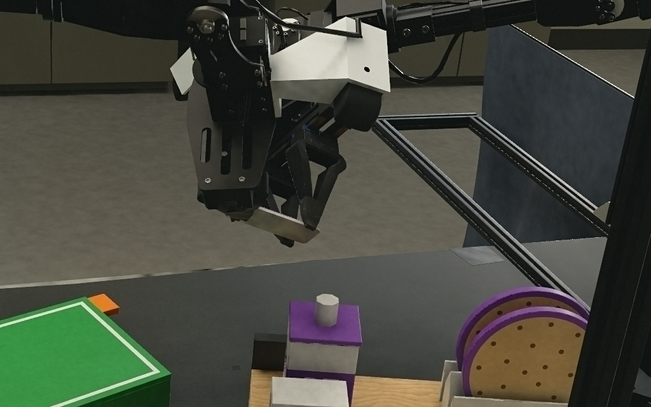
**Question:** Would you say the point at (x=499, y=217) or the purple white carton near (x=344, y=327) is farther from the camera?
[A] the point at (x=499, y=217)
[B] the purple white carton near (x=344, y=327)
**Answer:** [A]

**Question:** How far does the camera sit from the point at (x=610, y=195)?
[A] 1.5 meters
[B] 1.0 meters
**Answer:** [A]

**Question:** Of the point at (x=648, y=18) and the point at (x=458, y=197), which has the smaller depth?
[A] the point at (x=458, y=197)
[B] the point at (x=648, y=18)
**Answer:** [B]

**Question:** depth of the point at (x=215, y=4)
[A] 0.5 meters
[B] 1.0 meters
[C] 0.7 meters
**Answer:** [C]

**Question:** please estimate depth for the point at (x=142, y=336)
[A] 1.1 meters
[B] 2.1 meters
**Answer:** [A]

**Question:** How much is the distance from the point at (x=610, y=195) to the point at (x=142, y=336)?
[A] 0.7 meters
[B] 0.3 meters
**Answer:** [A]

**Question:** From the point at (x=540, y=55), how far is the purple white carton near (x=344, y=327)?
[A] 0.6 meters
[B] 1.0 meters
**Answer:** [B]

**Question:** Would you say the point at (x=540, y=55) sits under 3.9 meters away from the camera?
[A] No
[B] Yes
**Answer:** [B]

